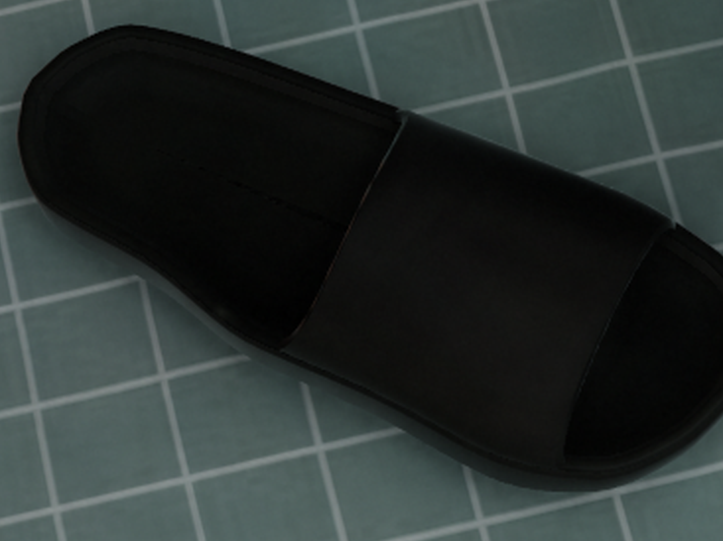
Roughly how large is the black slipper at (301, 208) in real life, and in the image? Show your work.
Real span ≈ 27.1 cm
Endpoints: (35, 76), (722, 417)
Span in pixels = √((722 - 35)² + (417 - 76)²) = 767 px
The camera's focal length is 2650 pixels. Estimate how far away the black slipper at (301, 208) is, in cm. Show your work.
Distance = focal length × real span / span in pixels = 2650 × 27.1 / 767 = 93.6 cm
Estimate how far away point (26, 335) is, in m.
0.950
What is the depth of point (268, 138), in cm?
94.4
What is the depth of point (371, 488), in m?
0.923
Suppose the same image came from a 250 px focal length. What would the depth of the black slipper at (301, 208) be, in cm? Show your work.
Distance = focal length × real span / span in pixels = 250 × 27.1 / 767 = 8.8 cm
